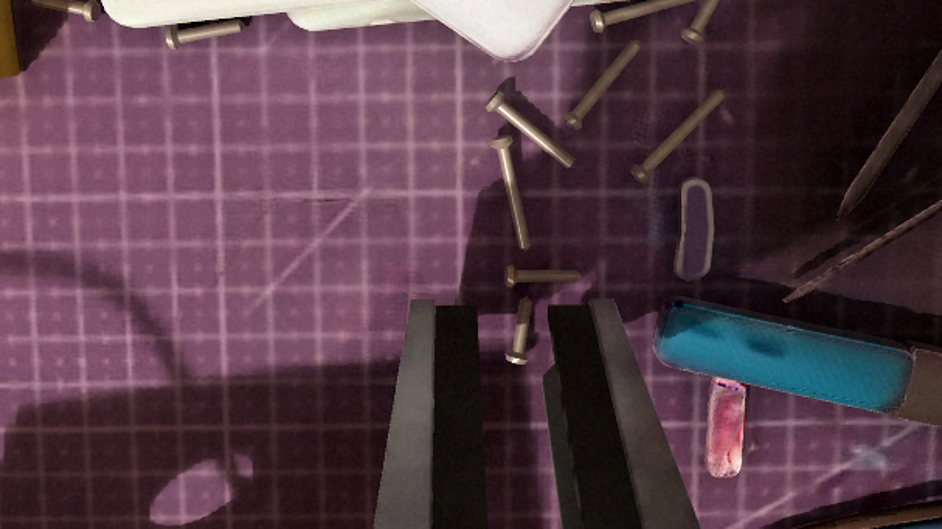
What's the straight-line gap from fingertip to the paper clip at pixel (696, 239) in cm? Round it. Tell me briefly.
5 centimetres in a straight line.
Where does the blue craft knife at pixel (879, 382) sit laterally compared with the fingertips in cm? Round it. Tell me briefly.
Roughly 7 centimetres right.
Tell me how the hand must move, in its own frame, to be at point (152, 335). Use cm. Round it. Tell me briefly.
It's 7 centimetres left, 1 centimetre down and 2 centimetres forward.
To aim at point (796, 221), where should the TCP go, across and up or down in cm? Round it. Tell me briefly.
Jog 6 centimetres right and 1 centimetre up.
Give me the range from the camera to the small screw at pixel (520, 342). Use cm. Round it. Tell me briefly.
17 centimetres or so.
